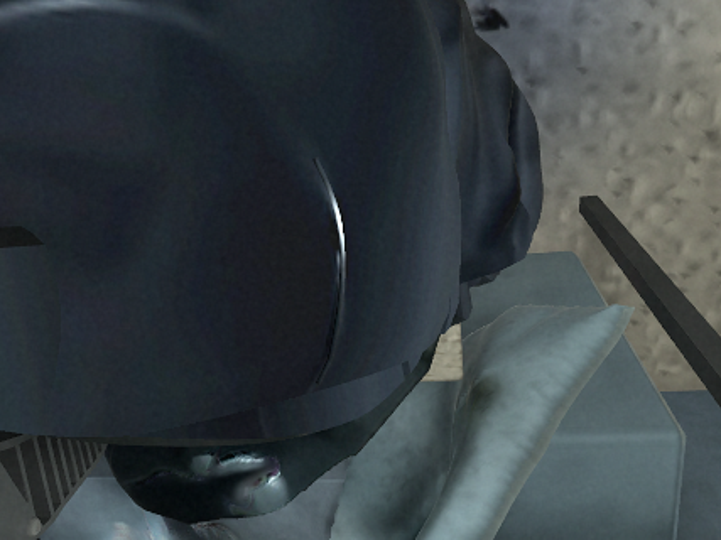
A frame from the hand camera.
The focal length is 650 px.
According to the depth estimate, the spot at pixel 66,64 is 110 mm from the camera.
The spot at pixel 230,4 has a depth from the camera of 128 mm.
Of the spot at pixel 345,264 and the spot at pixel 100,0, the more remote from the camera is the spot at pixel 345,264.
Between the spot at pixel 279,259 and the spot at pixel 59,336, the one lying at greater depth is the spot at pixel 279,259.
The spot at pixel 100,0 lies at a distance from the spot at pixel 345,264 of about 74 mm.
